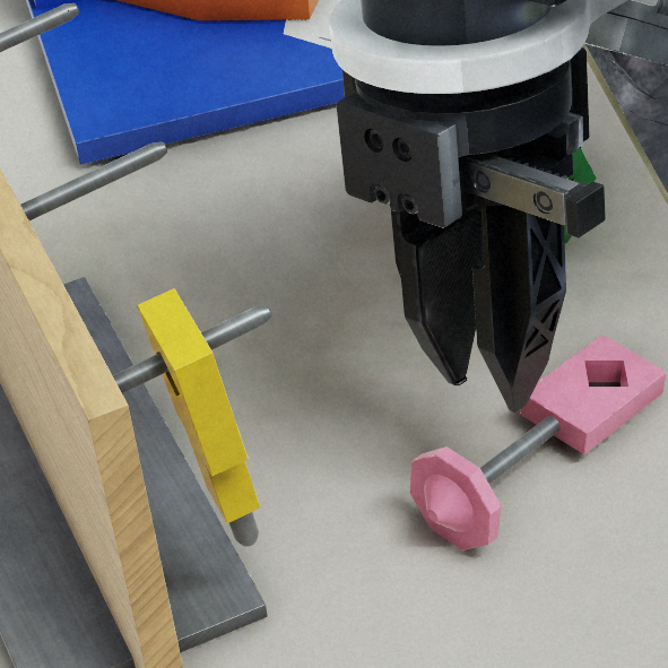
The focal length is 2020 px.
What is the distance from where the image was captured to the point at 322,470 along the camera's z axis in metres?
0.608

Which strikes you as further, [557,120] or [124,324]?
[124,324]

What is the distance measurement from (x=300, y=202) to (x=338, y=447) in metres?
0.112

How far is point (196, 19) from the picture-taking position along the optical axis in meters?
0.745

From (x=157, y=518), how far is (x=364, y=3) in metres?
0.169

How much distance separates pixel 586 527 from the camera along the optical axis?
1.923 ft

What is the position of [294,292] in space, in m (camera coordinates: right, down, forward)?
(-0.013, -0.014, 0.662)

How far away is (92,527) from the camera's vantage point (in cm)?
53.6

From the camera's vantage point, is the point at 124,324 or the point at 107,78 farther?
the point at 107,78

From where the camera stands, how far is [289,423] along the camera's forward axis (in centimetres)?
62.2

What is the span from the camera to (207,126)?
714 millimetres

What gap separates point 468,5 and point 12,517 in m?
0.211

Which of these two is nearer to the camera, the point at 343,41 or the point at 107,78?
the point at 343,41

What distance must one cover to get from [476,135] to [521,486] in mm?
134

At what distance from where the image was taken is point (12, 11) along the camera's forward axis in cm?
77.8

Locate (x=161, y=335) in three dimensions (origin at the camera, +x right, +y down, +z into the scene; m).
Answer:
(-0.041, 0.000, 0.486)

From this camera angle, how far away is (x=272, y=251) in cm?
67.6
